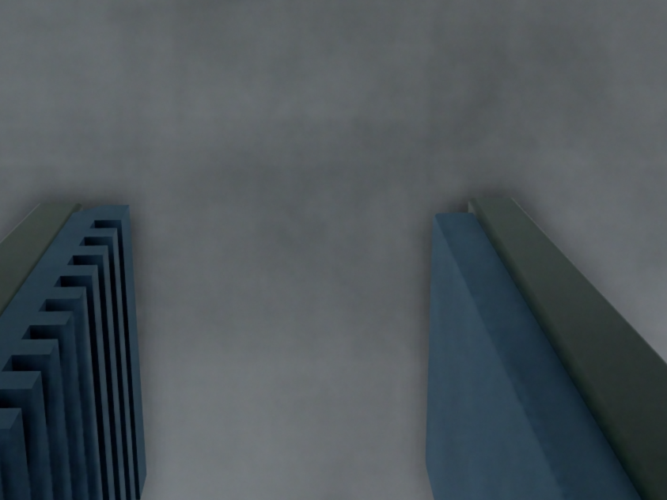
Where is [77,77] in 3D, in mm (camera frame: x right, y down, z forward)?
(-25, -17, 99)

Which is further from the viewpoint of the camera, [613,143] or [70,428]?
[613,143]

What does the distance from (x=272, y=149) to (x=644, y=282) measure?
0.041 meters

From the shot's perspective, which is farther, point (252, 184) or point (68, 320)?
point (252, 184)

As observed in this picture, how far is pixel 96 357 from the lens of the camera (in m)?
0.067

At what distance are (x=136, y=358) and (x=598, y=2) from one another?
2.17 inches

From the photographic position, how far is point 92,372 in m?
0.067

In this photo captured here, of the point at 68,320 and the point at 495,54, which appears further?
the point at 495,54

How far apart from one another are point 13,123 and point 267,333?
0.110 feet

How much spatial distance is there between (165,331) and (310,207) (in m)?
0.020

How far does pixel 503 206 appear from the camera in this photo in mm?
79

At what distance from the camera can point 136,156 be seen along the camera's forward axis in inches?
4.01

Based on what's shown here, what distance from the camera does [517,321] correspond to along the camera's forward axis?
5.9cm

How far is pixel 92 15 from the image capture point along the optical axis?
97 mm

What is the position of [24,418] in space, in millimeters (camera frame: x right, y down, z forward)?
(-15, 8, 50)

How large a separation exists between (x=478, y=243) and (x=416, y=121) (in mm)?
32

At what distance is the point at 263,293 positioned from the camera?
0.107 meters

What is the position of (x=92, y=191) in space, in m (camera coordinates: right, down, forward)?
(-0.024, -0.006, 0.103)

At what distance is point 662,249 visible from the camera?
0.352 feet

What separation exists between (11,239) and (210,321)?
38 millimetres

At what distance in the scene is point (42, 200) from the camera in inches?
4.05
